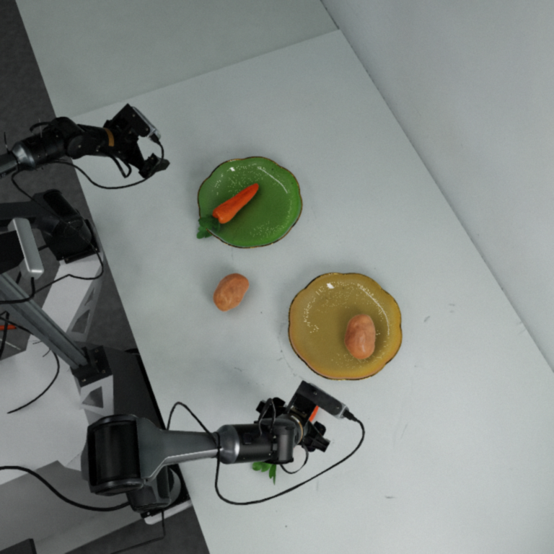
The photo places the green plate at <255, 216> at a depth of 1.46 m.
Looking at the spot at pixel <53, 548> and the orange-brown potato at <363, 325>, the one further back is the spot at pixel <53, 548>.
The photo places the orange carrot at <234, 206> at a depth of 1.44 m.
